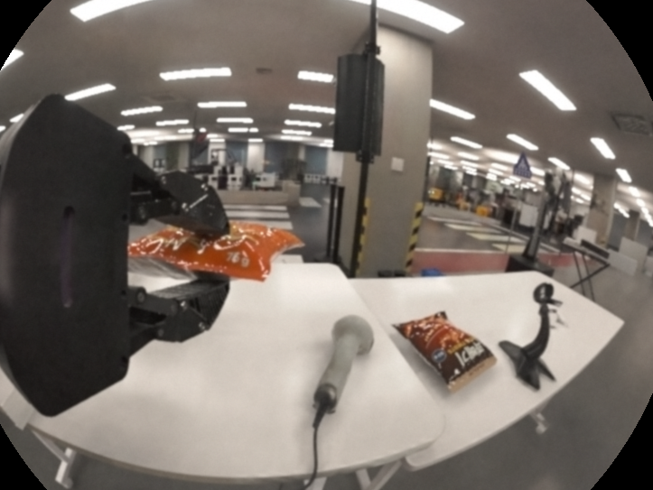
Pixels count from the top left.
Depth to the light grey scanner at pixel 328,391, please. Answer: Its depth is about 255 mm.
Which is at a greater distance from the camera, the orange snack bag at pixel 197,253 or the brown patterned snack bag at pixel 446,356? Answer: Looks like the brown patterned snack bag.
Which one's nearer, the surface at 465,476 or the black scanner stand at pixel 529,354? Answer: That's the black scanner stand at pixel 529,354.
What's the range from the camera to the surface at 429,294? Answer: 720 mm.
